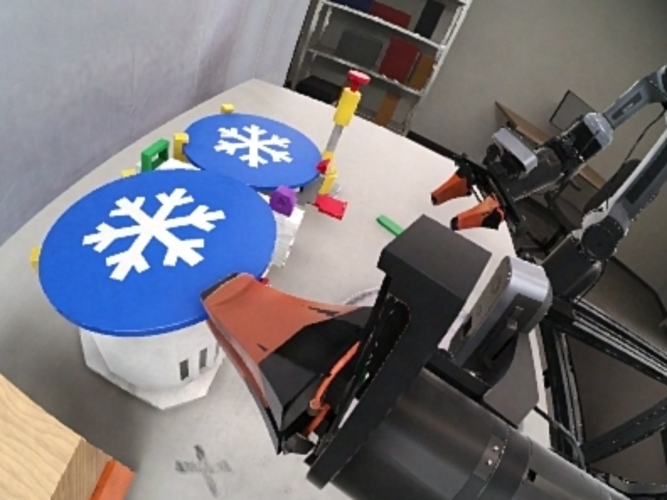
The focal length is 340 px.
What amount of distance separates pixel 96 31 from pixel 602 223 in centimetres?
77.4

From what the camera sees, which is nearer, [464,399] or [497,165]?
[464,399]

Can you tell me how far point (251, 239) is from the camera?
18.2cm

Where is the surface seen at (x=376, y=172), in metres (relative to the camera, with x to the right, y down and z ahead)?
(0.080, -0.144, 0.612)

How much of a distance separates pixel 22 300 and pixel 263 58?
101.2 cm

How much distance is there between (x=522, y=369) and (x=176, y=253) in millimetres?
176

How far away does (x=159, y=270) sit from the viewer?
0.499 ft

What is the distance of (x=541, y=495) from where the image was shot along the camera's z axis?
0.072 meters

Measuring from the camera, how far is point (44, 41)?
0.236m

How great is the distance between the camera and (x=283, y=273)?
0.367m

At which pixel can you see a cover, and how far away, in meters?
(93, 251), 0.152 meters

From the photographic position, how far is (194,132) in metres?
0.309

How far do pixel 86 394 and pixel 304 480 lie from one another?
7.43 inches

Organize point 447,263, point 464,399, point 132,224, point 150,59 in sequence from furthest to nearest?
point 150,59 > point 132,224 > point 464,399 > point 447,263

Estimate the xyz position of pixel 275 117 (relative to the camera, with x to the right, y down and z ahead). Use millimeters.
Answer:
(-117, -273, 646)

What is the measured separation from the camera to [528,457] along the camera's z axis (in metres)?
0.083

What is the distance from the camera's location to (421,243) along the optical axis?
0.068 meters

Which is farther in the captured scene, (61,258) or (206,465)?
(206,465)
